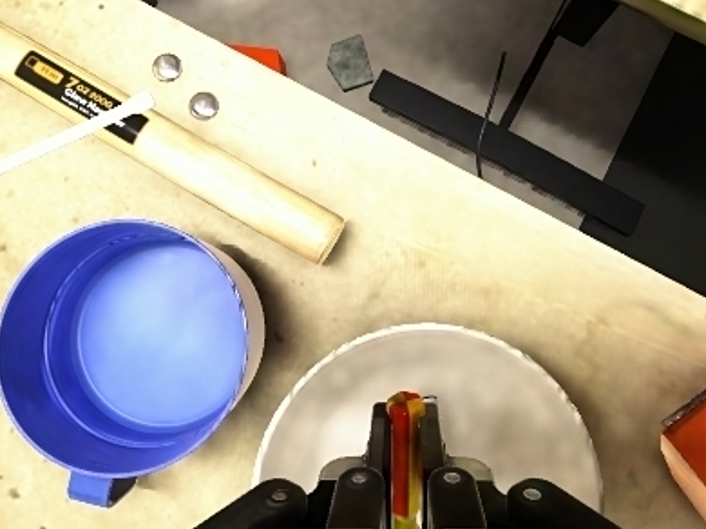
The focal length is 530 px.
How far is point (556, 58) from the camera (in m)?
1.251
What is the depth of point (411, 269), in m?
0.277
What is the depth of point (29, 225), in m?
0.278
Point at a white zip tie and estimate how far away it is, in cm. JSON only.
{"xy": [107, 118], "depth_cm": 22.3}
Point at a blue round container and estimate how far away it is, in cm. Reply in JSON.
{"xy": [134, 316], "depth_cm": 27.0}
